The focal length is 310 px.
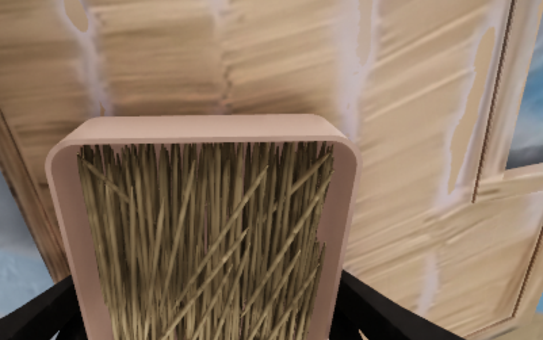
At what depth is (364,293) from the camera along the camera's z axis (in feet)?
0.297

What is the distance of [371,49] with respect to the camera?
93 millimetres

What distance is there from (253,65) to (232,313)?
0.082 metres

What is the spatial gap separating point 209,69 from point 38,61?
0.048 m

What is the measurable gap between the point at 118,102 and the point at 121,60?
0.012 metres

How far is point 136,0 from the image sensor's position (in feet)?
0.243

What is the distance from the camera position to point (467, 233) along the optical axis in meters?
0.131

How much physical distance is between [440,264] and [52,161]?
0.457 ft

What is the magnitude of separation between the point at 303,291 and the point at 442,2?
93mm

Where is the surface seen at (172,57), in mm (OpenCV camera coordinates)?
(-29, -32, 82)

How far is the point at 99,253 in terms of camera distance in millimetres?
88

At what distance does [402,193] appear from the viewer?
0.117m

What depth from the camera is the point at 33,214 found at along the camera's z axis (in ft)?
0.304

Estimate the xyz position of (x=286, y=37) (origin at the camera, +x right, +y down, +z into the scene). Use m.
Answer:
(0.002, -0.036, 0.086)

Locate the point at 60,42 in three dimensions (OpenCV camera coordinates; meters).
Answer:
(-0.058, -0.035, 0.074)

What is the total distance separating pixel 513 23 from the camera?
0.317 feet

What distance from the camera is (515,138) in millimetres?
126

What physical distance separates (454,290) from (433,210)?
43mm
